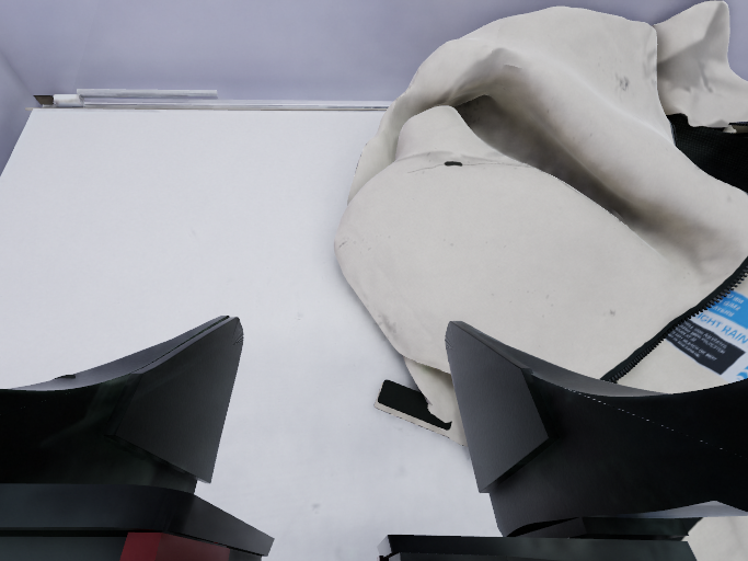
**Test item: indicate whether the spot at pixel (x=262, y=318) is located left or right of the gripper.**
Left.

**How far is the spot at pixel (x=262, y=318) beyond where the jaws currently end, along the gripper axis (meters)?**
0.088 m.

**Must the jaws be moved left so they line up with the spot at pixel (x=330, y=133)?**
Yes.

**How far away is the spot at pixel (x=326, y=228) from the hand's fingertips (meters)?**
0.224 m.

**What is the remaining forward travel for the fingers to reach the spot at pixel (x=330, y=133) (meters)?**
0.336 m.

